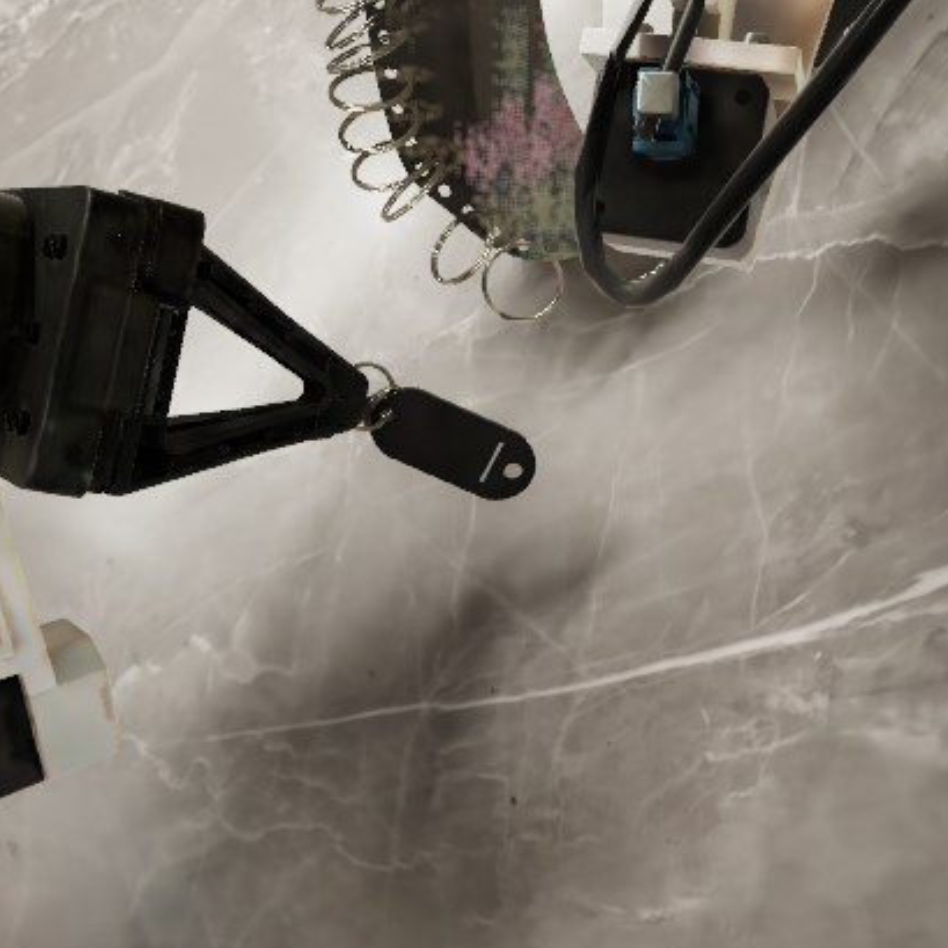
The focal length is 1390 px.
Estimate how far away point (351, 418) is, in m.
0.378
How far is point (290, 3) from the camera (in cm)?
50.0
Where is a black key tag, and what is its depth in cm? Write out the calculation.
Pixel: (487, 450)
Opposite edges: (420, 470), (452, 403)
Apparent size = sqrt((452 - 420)**2 + (470 - 403)**2) = 74 px
Real size ~ 2.2 cm
Distance from the camera = focal length * real size / apparent size = 1390 * 2.2 / 74 = 41.3 cm
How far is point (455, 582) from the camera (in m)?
0.435
